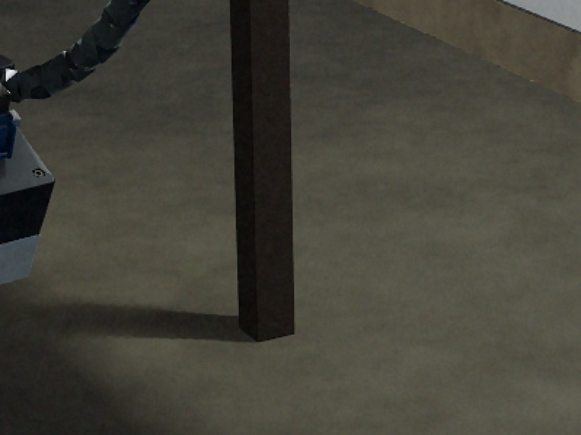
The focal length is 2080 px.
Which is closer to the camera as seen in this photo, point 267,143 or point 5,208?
point 5,208

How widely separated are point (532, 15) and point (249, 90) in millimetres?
1443

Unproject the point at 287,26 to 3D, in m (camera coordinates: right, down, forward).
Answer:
(-0.003, -0.190, 2.075)

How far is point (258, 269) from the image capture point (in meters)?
2.15

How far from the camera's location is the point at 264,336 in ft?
7.14

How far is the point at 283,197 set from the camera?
2135 millimetres

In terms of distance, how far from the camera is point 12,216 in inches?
25.74

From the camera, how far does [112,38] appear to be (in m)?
0.61

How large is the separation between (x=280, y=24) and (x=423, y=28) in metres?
1.37

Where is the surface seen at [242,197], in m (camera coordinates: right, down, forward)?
(-0.049, -0.021, 2.143)

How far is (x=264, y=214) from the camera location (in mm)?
2130

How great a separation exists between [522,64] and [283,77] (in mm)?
1442

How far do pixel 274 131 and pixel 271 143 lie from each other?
12 millimetres

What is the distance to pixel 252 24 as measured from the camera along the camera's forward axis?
2055 mm

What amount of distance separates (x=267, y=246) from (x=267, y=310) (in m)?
0.07

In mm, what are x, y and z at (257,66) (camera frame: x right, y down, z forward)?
(-33, -150, 2072)

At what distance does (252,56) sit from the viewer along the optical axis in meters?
2.07

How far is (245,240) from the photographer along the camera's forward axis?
2.16 metres
